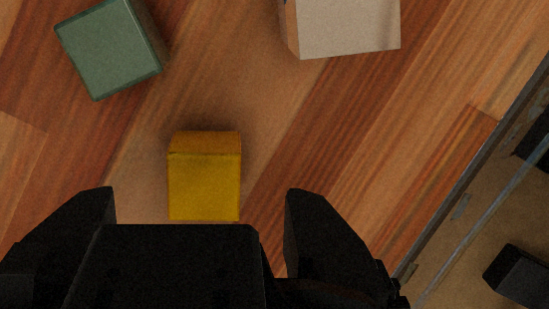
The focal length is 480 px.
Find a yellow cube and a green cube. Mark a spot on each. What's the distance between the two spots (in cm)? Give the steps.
Yellow cube: at (198, 166), depth ~ 18.1 cm
Green cube: at (117, 33), depth ~ 16.8 cm
Gap in the image plane ~ 5.5 cm
Depth gap = 18.1 - 16.8 = 1.3 cm
Straight-line distance = sqrt(gap in the image plane**2 + depth gap**2) = sqrt(5.5**2 + 1.3**2) = 5.7 cm
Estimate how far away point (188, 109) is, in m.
0.21
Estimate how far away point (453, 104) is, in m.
0.20
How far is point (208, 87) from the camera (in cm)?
20.3
